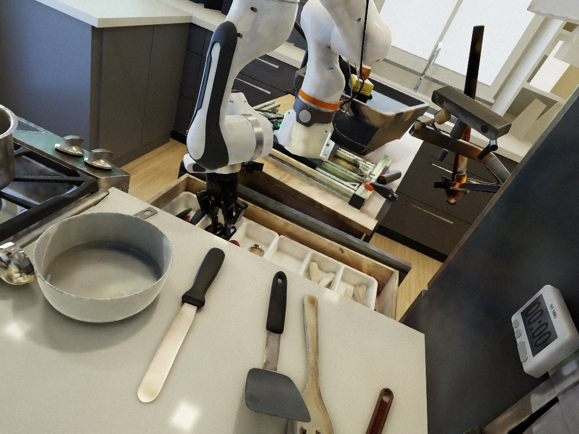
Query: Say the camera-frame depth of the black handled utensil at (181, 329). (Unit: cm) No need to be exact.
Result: 53 centimeters
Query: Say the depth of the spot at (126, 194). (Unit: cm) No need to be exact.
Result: 73 centimeters
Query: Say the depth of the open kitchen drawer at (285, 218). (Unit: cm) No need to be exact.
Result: 97 centimeters
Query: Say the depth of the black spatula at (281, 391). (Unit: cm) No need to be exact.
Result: 47 centimeters
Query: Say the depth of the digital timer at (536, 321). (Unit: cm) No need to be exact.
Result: 38 centimeters
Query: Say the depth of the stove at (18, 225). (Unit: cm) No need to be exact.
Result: 54 centimeters
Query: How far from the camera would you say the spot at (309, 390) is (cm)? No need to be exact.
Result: 51 centimeters
